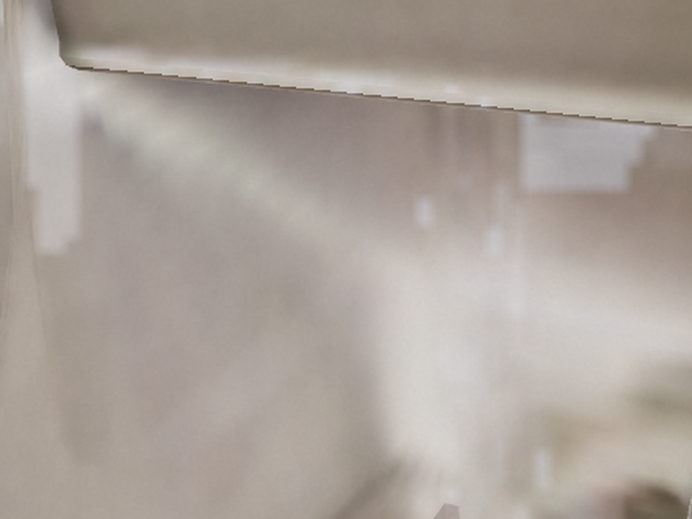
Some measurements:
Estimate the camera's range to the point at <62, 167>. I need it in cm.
Roughly 11 cm
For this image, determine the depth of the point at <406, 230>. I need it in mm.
Roughly 172 mm
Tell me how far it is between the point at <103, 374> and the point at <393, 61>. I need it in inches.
Roughly 2 in
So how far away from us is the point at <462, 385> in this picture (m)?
Roughly 0.19 m
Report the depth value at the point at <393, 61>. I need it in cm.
Roughly 9 cm
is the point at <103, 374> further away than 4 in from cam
Yes
